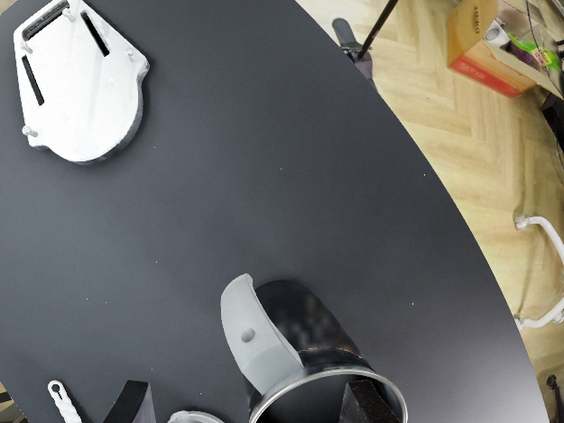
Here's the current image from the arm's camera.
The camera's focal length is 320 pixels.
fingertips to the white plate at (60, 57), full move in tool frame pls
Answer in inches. 10 inches to the left; 10 inches up; 11 inches forward
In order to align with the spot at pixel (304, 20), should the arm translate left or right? Right
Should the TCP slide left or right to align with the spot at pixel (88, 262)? Left
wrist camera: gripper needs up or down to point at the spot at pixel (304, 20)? Up
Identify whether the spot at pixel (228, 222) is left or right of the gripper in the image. Left
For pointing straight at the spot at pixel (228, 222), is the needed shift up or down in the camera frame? Up
